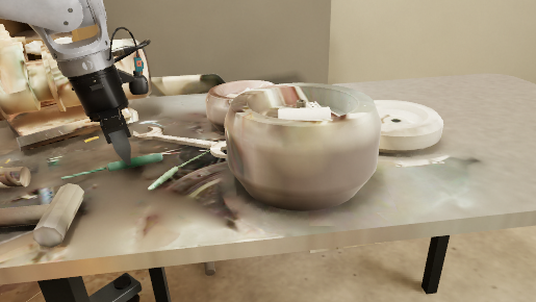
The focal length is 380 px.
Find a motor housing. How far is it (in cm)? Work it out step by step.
Position in the image: (264, 139)
Edge pixels: (225, 147), (378, 147)
Apparent span = 378 - 225 = 153 px
True span ≈ 20.4 cm
Depth = focal length * true span / apparent span = 380 * 20.4 / 153 = 50.7 cm
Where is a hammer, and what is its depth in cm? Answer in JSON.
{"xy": [52, 231], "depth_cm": 46.1}
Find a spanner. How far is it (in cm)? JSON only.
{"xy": [153, 133], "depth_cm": 77.5}
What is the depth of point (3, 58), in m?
0.712
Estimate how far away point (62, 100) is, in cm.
79.2
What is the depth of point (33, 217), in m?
0.496
